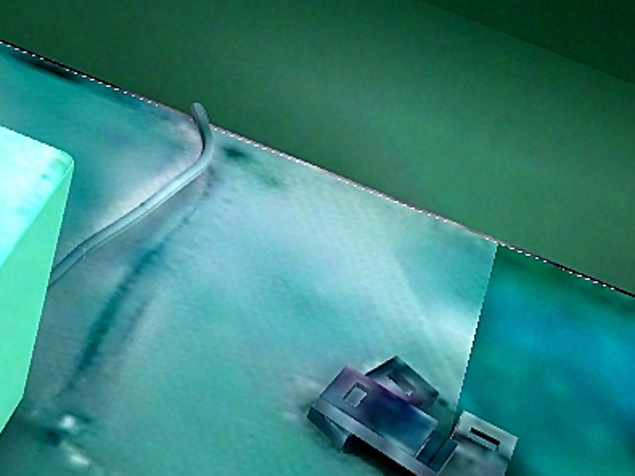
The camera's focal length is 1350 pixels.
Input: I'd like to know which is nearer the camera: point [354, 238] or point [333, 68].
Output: Point [354, 238] sits closer.
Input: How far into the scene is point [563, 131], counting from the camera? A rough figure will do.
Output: Approximately 2.0 m.
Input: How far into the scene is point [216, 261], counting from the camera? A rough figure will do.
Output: Around 0.5 m.
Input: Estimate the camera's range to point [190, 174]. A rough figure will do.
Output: Close to 0.5 m.
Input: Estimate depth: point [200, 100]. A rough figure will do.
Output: It's 1.8 m away.
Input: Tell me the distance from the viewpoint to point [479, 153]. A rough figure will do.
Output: Maybe 1.9 m.
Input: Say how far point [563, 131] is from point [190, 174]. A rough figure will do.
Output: Roughly 1.6 m.
